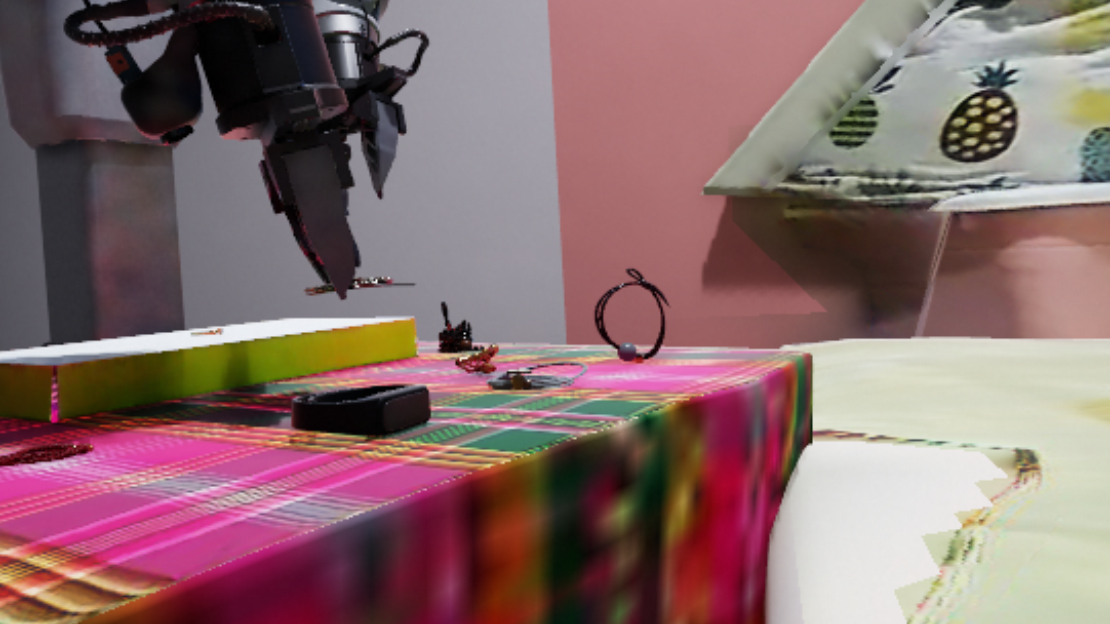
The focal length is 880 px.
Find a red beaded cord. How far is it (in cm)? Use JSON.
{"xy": [68, 450], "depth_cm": 39.1}
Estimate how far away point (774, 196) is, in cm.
131.0
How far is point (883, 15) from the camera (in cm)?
126.2
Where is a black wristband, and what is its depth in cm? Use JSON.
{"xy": [403, 407], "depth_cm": 40.3}
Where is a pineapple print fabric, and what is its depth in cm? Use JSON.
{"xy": [1045, 89], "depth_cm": 124.1}
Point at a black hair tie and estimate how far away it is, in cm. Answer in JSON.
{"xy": [628, 352], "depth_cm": 60.2}
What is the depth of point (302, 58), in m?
0.484
